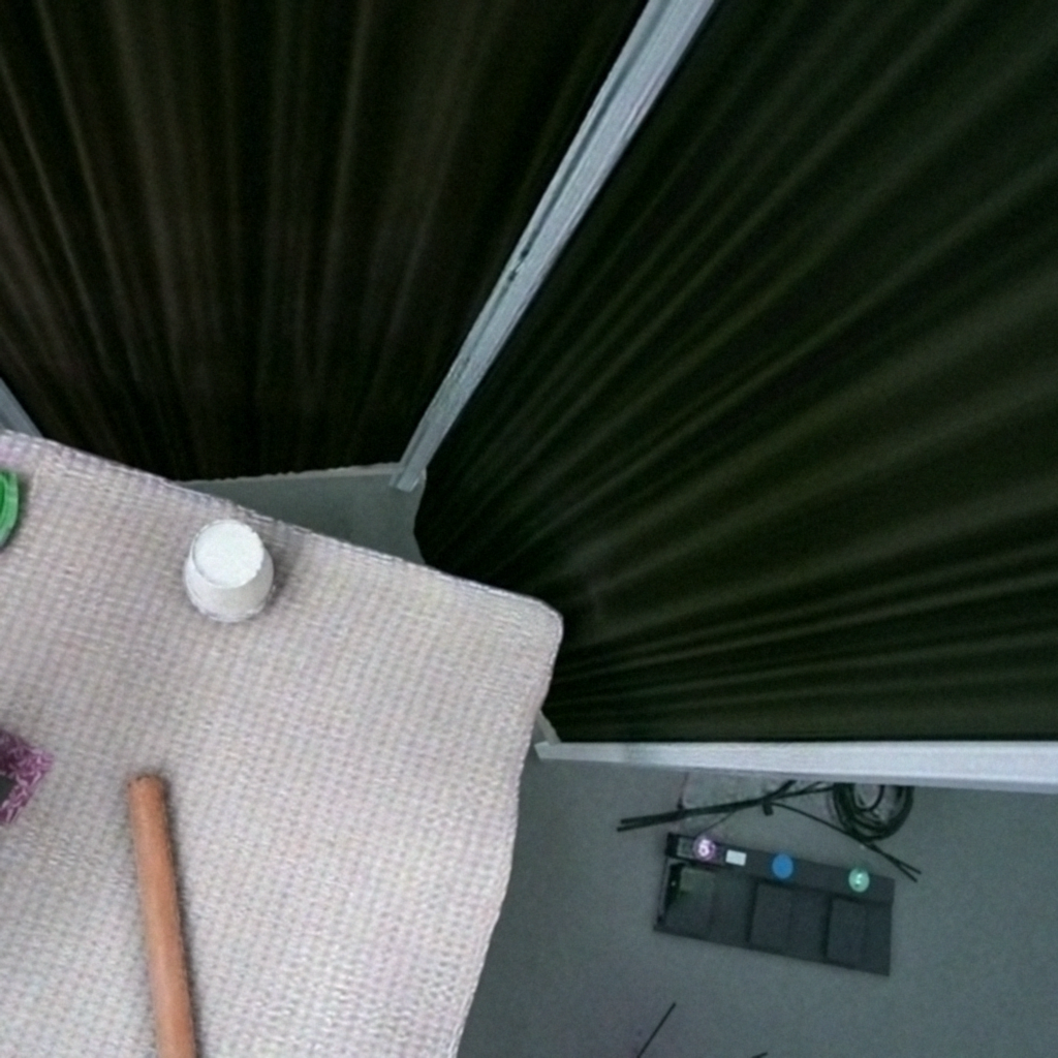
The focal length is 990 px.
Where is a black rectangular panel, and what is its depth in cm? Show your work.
Pixel: (688, 901)
Edges: (768, 953), (787, 856)
Span in the image = √((787 - 768)² + (953 - 856)²) = 99 px
Physical span ≈ 15.9 cm
Depth = focal length · physical span / span in the image = 990 · 15.9 / 99 = 159.0 cm
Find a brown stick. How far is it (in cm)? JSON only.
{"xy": [169, 975], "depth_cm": 73.5}
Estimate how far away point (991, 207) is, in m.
0.379
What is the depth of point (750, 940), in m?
1.592
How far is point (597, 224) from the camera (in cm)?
74.3
